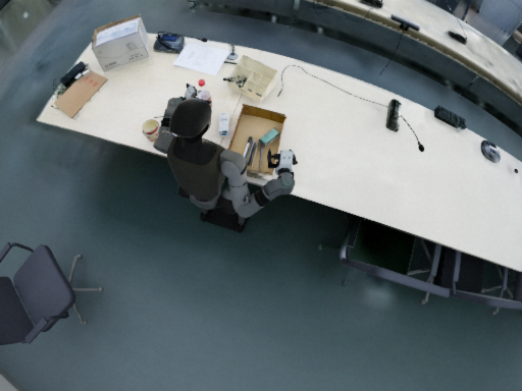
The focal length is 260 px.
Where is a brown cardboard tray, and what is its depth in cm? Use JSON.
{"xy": [246, 126], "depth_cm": 128.8}
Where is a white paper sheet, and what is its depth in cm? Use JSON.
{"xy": [206, 55], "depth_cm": 141.0}
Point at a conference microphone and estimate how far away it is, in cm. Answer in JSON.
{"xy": [175, 43], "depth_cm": 140.9}
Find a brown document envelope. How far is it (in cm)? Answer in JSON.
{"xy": [85, 86], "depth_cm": 133.2}
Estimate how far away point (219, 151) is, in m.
0.891
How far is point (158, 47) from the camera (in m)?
1.417
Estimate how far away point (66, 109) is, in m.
1.270
